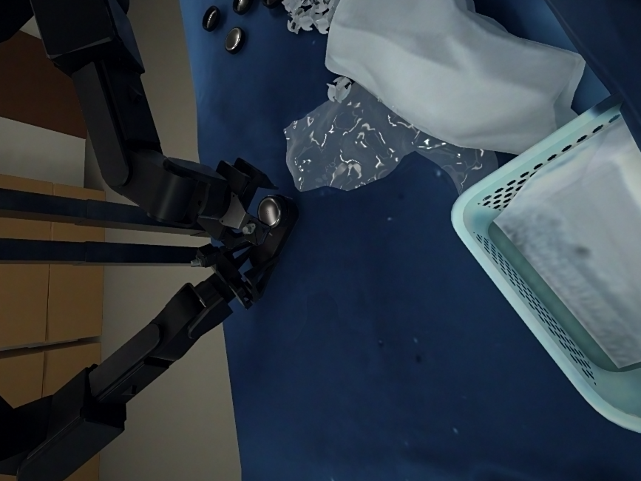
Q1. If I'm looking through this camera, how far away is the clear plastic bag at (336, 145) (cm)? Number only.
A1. 54.3

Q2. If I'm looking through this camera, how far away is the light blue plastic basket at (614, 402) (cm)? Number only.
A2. 33.5

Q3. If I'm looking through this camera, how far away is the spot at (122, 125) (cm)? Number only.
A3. 35.2

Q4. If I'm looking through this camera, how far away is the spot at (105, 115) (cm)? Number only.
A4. 34.4

